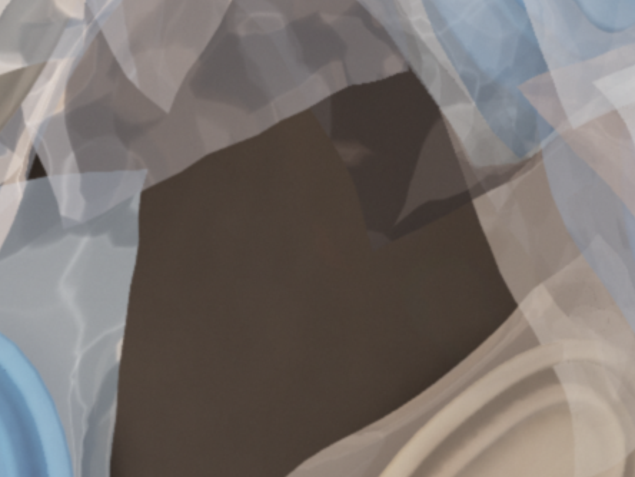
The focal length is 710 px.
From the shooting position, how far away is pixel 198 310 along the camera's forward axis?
23.2 centimetres

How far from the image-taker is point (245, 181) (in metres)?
0.240

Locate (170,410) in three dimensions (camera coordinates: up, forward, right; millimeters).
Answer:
(-57, 226, -48)

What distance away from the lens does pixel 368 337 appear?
0.242m

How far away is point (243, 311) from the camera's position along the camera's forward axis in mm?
235

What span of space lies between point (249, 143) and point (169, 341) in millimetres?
72

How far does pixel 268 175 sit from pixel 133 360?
7.7 centimetres

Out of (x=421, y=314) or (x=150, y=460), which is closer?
(x=150, y=460)

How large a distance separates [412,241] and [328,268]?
3.2 cm

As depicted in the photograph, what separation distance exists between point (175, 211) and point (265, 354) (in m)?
0.057

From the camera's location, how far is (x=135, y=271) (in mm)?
229

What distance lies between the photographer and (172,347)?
0.750 feet

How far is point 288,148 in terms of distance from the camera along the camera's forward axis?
0.244m

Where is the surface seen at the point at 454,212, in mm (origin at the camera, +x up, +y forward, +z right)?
(9, 253, 49)

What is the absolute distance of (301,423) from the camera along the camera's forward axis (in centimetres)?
23.4
